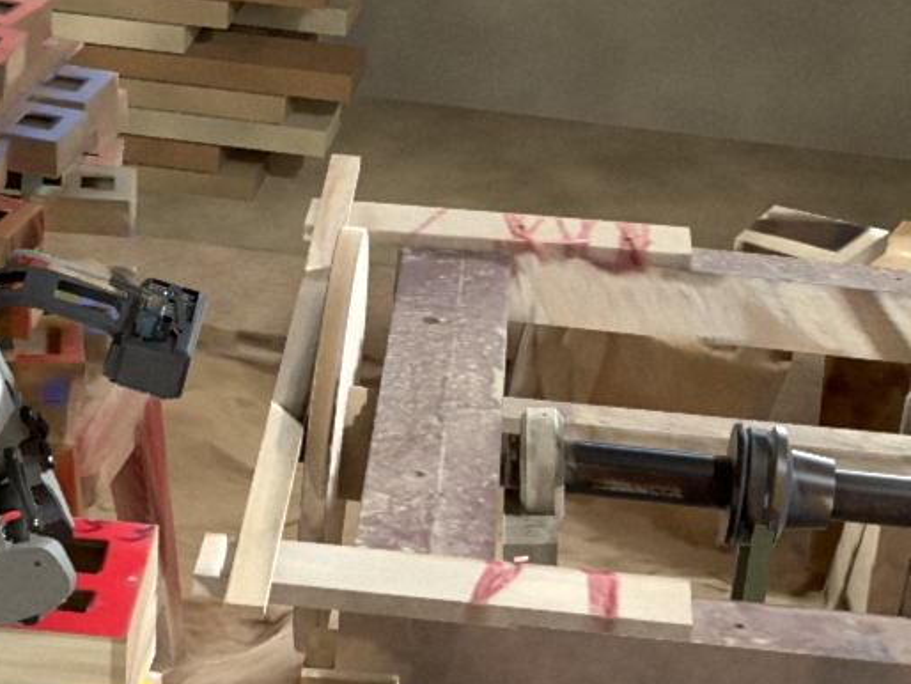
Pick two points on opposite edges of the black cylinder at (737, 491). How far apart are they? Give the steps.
Real span: about 8.5 cm
Endpoints: (737, 423), (737, 543)
Span in the image = 543 - 423 = 120 px
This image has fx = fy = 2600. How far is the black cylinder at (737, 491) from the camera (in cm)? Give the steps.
Depth = focal length * real span / span in the image = 2600 * 8.5 / 120 = 184.2 cm
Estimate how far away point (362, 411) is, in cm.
184.0
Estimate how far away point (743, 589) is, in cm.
192.3
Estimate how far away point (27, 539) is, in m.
1.222
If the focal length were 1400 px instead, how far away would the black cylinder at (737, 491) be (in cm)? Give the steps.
Depth = focal length * real span / span in the image = 1400 * 8.5 / 120 = 99.2 cm
